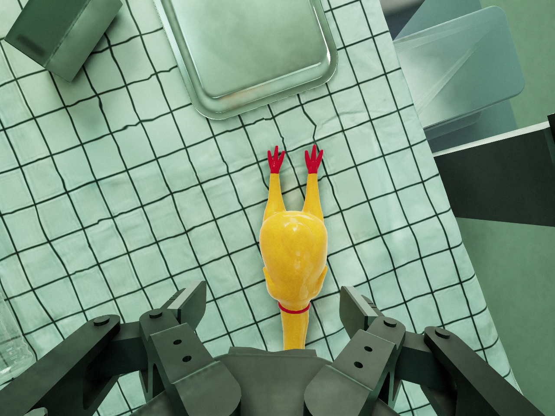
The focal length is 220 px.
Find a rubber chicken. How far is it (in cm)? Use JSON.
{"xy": [284, 275], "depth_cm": 22.0}
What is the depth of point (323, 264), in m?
0.236
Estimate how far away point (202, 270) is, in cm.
27.5
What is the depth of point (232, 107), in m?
0.265
